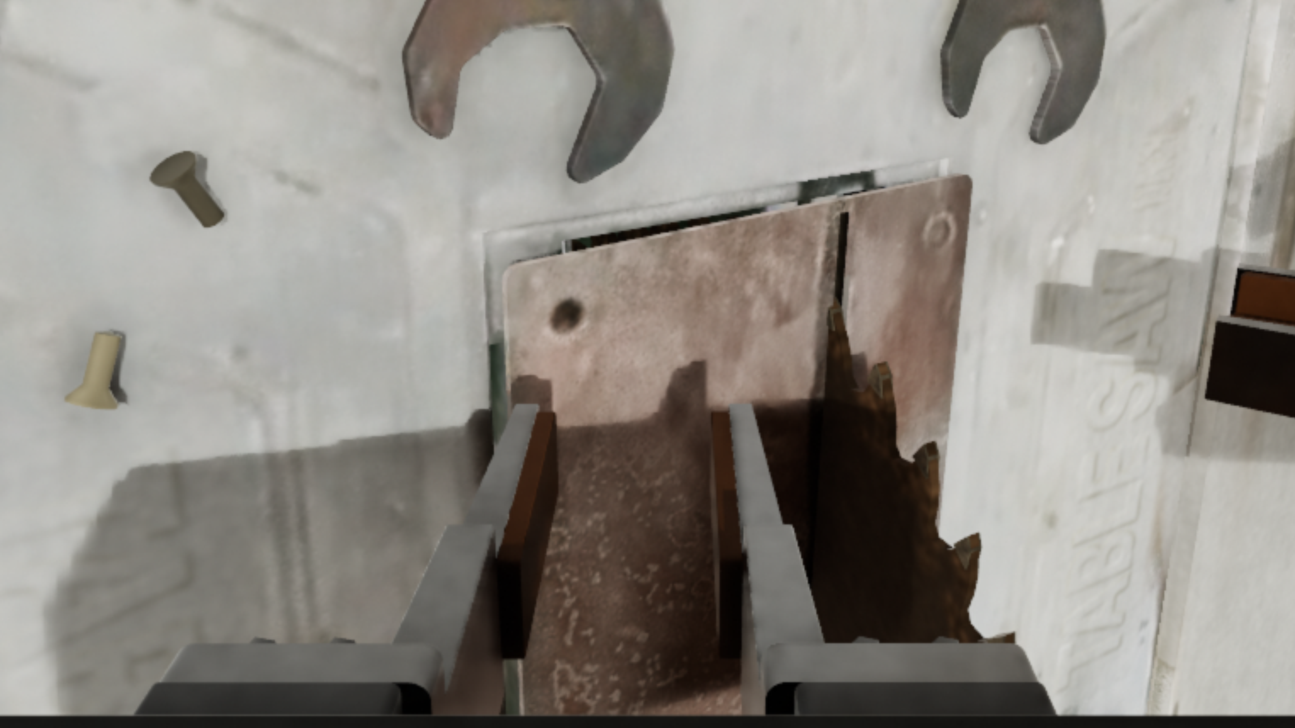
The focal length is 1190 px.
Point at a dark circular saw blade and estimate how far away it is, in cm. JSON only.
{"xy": [891, 515], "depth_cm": 26.1}
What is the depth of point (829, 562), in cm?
28.3
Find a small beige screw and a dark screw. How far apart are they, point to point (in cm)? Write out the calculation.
Small beige screw: pixel (89, 397), depth ~ 18.8 cm
Dark screw: pixel (202, 202), depth ~ 19.1 cm
Gap in the image plane ~ 3.5 cm
Depth gap = 19.1 - 18.8 = 0.3 cm
Straight-line distance = sqrt(gap in the image plane**2 + depth gap**2) = sqrt(3.5**2 + 0.3**2) = 3.5 cm
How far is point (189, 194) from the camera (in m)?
0.19
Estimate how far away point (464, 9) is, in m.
0.21
